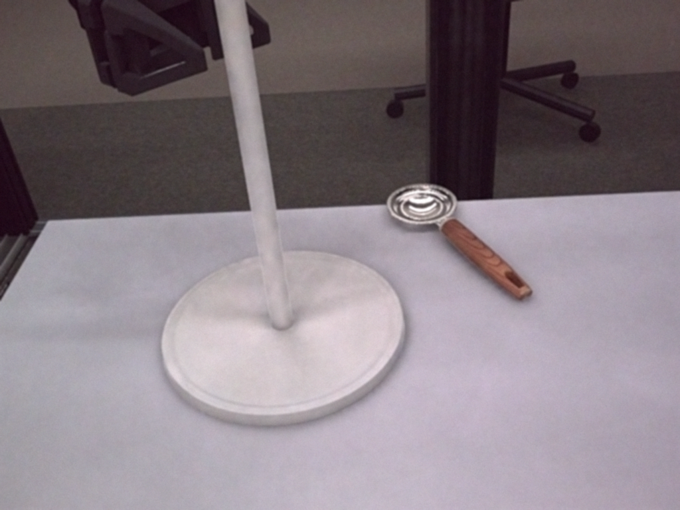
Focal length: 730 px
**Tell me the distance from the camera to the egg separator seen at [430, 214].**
approx. 77 centimeters

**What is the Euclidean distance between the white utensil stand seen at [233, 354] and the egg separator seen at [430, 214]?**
approx. 27 centimeters

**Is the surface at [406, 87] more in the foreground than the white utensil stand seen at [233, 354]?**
no

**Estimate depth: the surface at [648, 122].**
approx. 216 centimeters

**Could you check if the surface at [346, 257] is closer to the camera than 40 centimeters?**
no

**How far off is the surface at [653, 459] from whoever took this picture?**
approx. 51 centimeters

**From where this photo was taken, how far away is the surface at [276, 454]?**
approx. 53 centimeters

